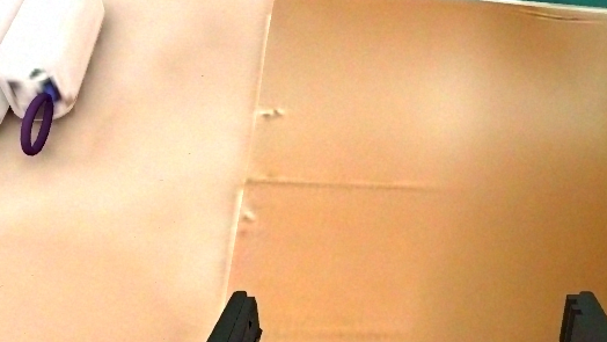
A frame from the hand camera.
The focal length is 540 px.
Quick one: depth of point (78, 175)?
0.297 m
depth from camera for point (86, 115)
0.325 m
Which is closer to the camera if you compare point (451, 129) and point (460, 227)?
point (460, 227)
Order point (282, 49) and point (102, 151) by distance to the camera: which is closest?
point (102, 151)
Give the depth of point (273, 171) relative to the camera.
0.295 m
